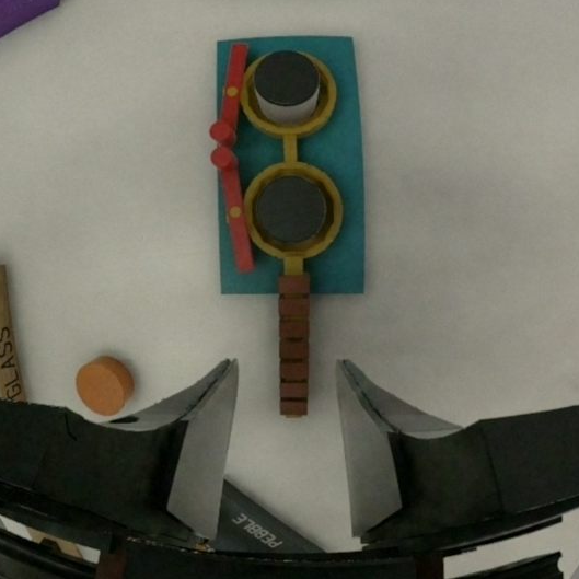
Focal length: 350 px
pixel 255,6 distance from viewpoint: 15.9 cm
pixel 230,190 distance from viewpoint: 16.1 cm
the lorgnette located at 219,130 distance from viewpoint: 14.4 cm
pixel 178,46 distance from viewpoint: 16.4 cm
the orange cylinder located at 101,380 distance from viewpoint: 18.0 cm
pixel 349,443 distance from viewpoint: 11.1 cm
